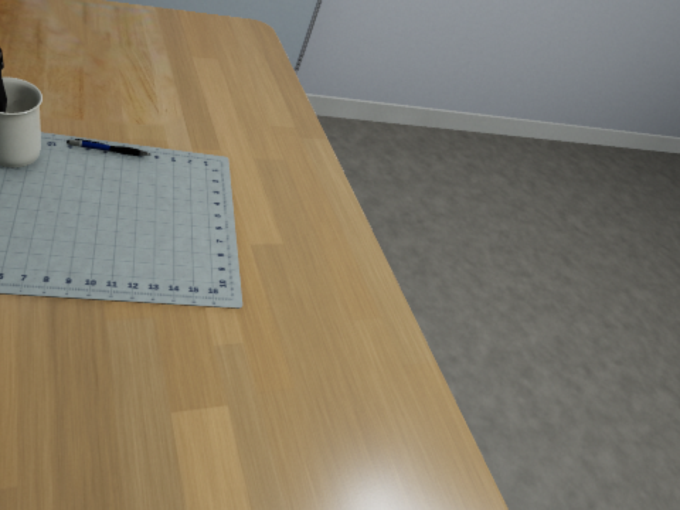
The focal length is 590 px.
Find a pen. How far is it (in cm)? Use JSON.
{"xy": [129, 150], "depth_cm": 89.0}
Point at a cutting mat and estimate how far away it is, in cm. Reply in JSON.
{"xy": [129, 233], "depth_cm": 79.6}
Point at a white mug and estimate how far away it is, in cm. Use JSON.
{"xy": [9, 146], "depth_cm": 78.5}
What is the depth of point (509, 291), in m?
2.090
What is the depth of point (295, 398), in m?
0.697
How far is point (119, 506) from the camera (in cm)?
56.6
